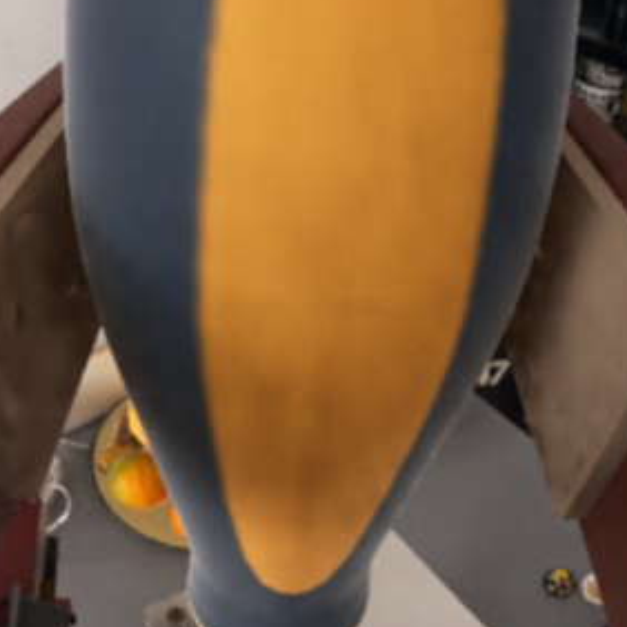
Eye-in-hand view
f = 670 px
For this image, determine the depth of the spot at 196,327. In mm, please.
The spot at 196,327 lies at roughly 41 mm from the camera.

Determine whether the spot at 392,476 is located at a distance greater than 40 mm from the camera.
Yes.

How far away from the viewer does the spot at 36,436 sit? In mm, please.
The picture puts the spot at 36,436 at a depth of 47 mm.

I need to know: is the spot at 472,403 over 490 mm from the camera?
Yes.

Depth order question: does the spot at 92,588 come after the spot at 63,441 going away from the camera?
No.

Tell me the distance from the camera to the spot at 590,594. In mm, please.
From the lens, the spot at 590,594 is about 671 mm away.

